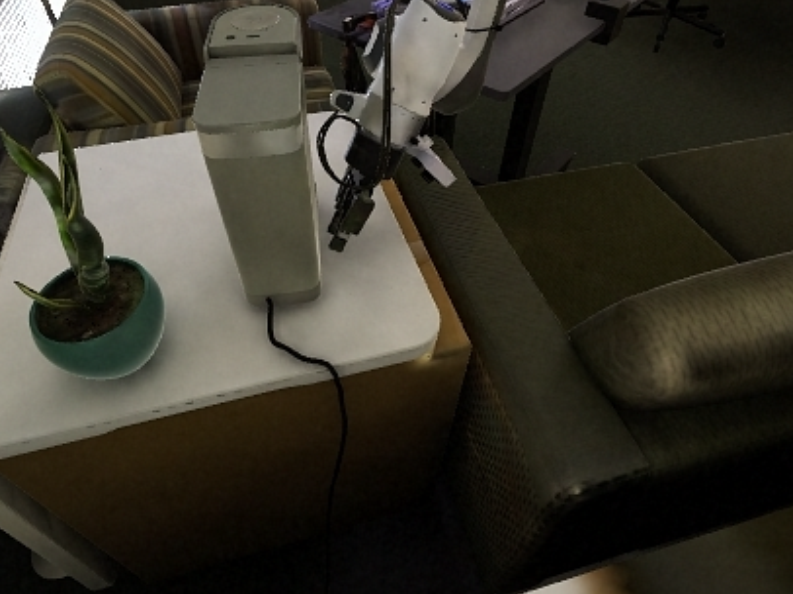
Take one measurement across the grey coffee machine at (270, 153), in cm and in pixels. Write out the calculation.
Real span ~ 11.1 cm
Edge pixels: (205, 160), (310, 150)
Span in the image = sqrt((310 - 205)**2 + (160 - 150)**2) = 105 px
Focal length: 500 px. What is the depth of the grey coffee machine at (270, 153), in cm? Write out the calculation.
Depth = focal length * real span / span in the image = 500 * 11.1 / 105 = 52.9 cm
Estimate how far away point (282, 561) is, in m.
1.066
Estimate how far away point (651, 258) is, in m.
1.060
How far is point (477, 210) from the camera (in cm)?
91.0
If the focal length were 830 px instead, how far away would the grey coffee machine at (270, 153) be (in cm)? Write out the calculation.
Depth = focal length * real span / span in the image = 830 * 11.1 / 105 = 87.7 cm
